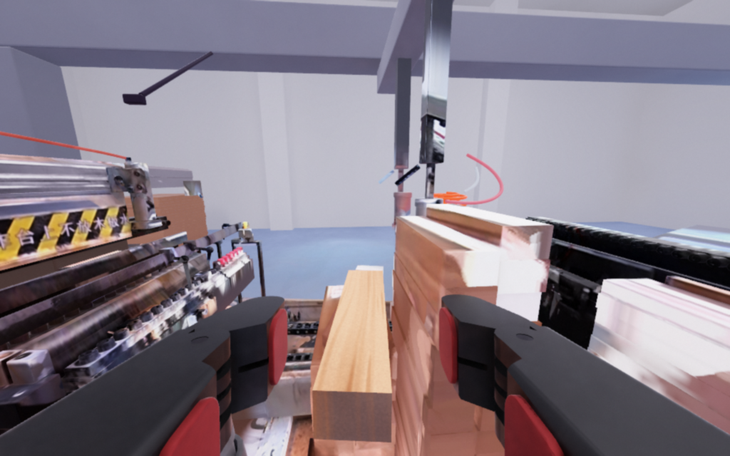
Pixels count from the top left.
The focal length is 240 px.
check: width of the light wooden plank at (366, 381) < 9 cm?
yes
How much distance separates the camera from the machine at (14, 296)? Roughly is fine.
45 cm
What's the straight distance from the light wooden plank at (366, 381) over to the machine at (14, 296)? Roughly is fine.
74 cm
